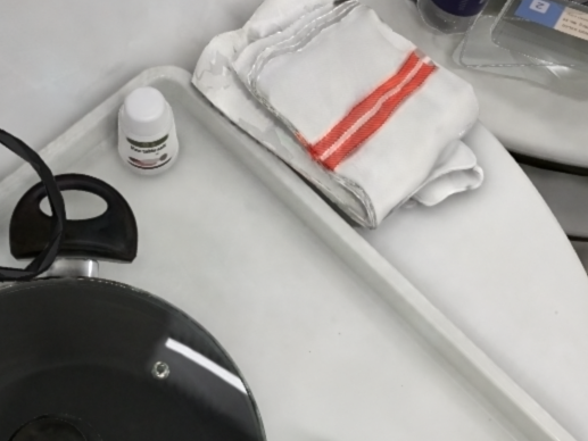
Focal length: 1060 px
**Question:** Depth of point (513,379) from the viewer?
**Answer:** 77.3cm.

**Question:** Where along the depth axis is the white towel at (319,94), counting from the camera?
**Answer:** 79.2cm.

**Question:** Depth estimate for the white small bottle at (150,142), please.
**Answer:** 76.7cm.

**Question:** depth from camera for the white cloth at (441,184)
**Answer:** 81.2cm.

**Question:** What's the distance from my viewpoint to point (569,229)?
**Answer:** 117.6cm.

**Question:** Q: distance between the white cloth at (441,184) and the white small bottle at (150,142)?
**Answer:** 22.1cm.

